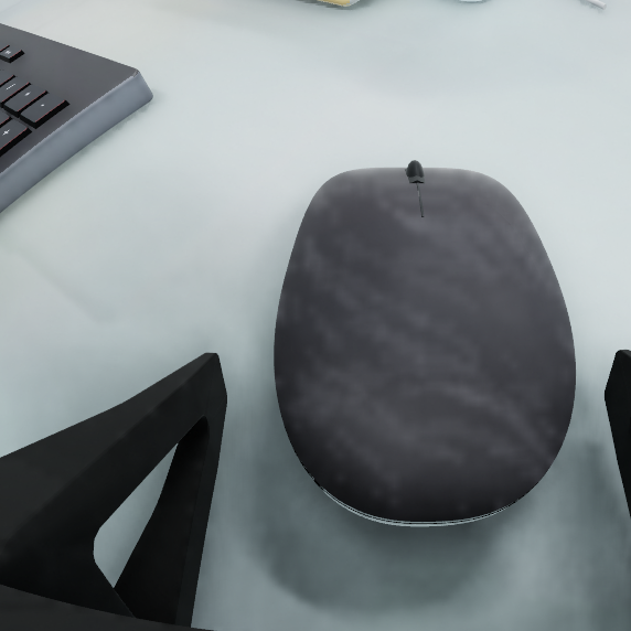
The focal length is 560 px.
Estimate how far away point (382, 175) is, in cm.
15.4
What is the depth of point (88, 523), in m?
0.060
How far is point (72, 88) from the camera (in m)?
0.202
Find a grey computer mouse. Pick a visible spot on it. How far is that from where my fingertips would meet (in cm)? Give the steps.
Where the fingertips would meet: at (420, 377), depth ≈ 12.0 cm
Grey computer mouse: at (451, 375), depth ≈ 9.9 cm
Ahead = object depth - fingertip depth = 9.9 - 12.0 = -2.1 cm
Right of the fingertips ≈ 0.4 cm
Down from the fingertips ≈ -0.5 cm
Distance = sqrt(ahead^2 + right^2 + down^2) = sqrt((-2.1)^2 + 0.4^2 + (-0.5)^2) = 2.2 cm
